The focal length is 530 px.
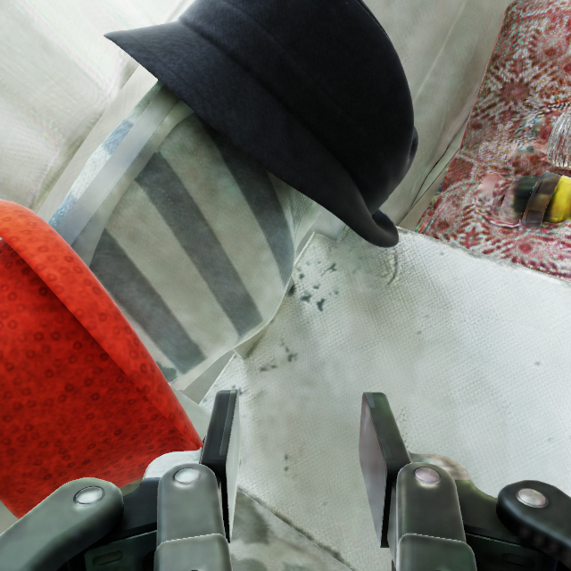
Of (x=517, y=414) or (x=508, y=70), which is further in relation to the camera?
(x=508, y=70)

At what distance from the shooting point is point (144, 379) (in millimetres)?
244

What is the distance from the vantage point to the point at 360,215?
364 mm

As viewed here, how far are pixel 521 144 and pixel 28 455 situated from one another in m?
0.625

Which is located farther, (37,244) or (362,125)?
(362,125)

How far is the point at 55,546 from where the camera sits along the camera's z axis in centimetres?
9.1

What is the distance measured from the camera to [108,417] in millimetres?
275

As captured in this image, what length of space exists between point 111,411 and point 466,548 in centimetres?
22.6

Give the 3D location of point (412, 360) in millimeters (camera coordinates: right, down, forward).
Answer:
(104, 62, 433)

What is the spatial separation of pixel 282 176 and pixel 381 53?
0.115 m

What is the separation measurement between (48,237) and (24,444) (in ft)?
0.335

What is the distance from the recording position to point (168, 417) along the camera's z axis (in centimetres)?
25.3

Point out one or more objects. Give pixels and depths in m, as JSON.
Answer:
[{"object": "black hat", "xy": [309, 70], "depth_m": 0.313}]

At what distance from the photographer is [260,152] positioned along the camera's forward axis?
291 millimetres

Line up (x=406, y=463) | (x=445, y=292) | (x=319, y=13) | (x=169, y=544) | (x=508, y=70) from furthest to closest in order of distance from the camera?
(x=508, y=70)
(x=445, y=292)
(x=319, y=13)
(x=406, y=463)
(x=169, y=544)

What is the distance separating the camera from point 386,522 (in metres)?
0.119

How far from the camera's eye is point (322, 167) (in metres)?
0.327

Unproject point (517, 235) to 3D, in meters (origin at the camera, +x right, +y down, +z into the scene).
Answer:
(0.266, -0.057, 0.610)
